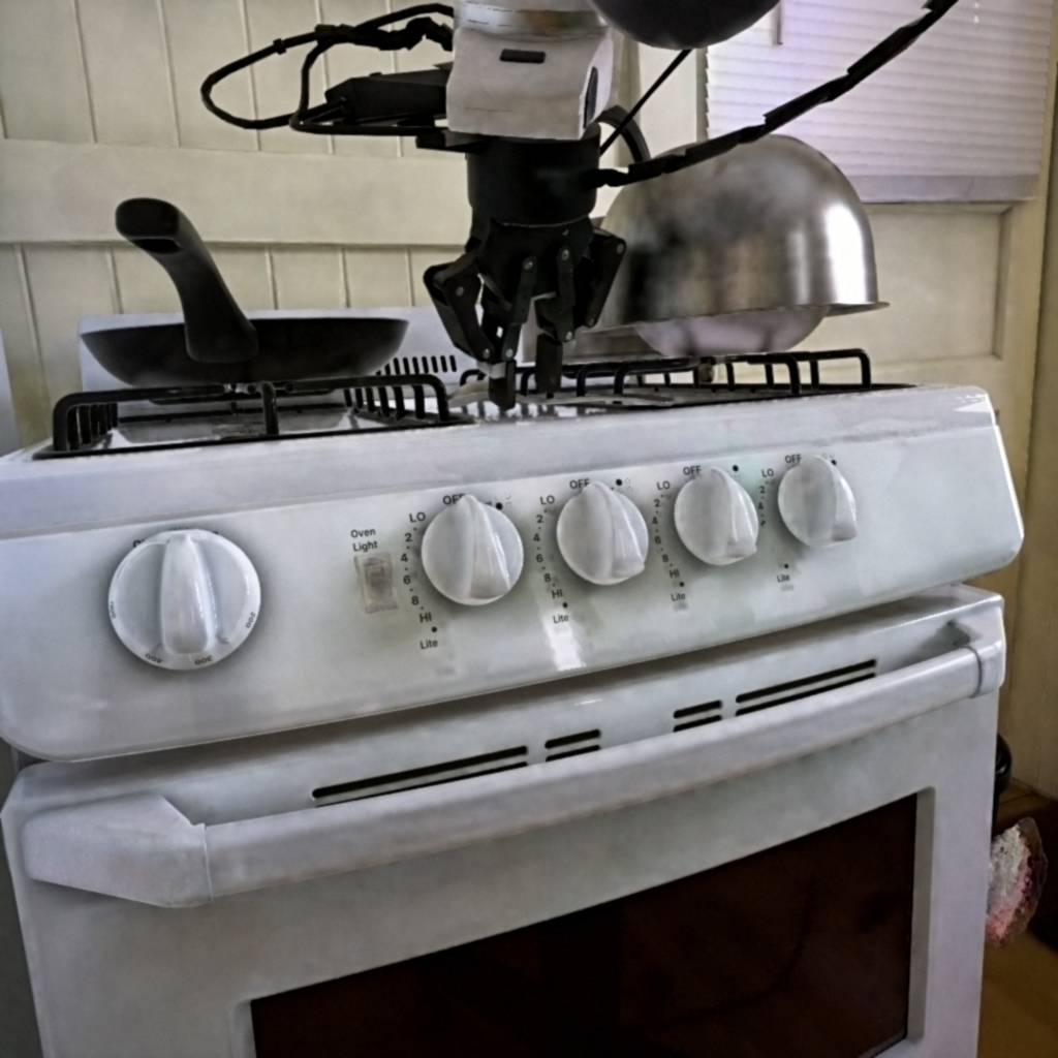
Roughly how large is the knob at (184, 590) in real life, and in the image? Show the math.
Real span ≈ 5.9 cm
Edge pixels: (184, 530), (184, 669)
Apparent span = 669 − 530 = 139 px
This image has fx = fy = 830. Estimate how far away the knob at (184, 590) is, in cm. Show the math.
Distance = focal length × real span / apparent span = 830 × 5.9 / 139 = 35.2 cm
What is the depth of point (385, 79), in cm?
45.6
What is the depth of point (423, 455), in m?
0.42
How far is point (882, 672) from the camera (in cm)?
52.5
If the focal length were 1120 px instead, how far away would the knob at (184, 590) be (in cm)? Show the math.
Distance = focal length × real span / apparent span = 1120 × 5.9 / 139 = 47.5 cm
